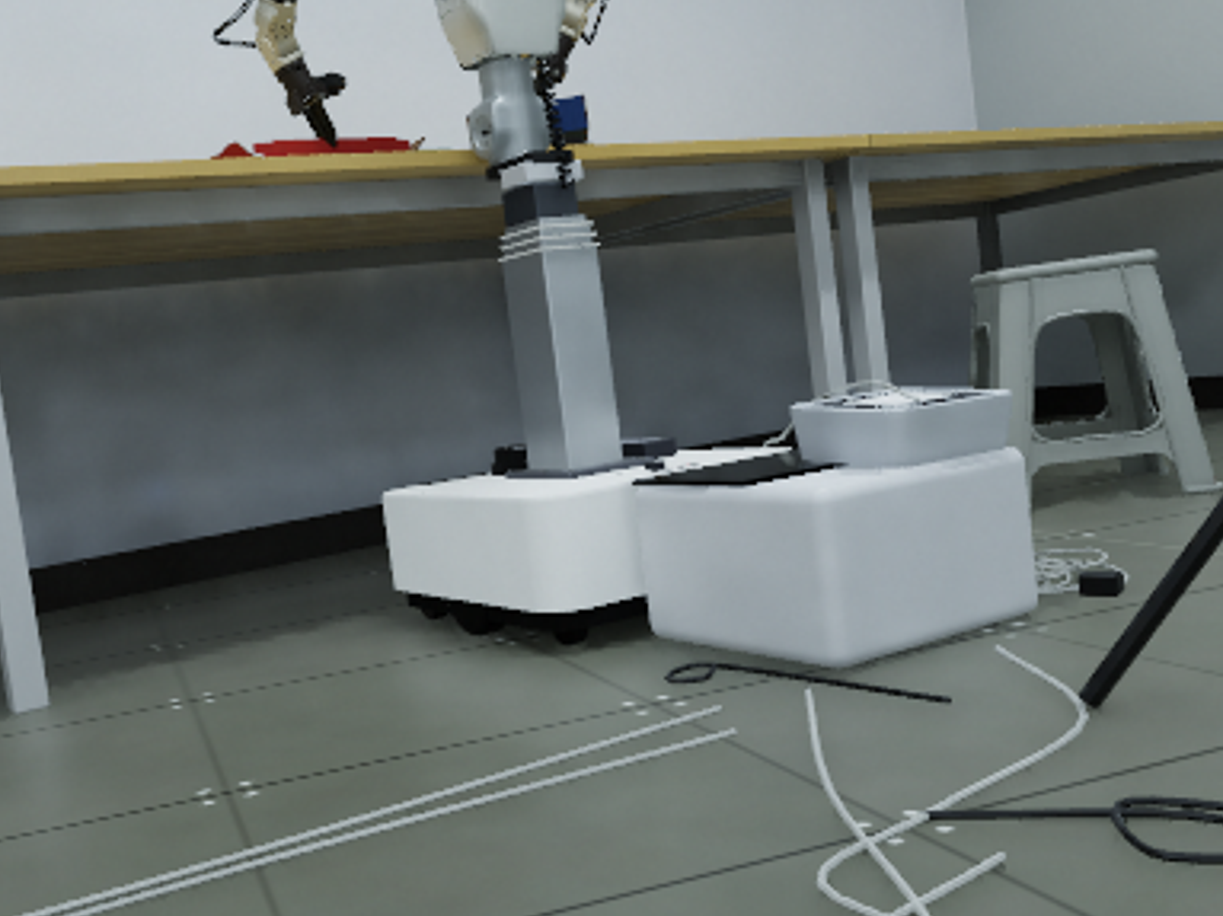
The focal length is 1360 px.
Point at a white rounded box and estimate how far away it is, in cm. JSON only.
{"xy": [707, 563], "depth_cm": 174.3}
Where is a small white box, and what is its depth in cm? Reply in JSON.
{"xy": [847, 419], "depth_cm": 169.3}
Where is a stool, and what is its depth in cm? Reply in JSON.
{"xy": [1007, 359], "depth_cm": 257.8}
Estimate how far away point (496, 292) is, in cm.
359.9
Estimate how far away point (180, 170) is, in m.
1.964
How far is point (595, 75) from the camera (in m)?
3.768
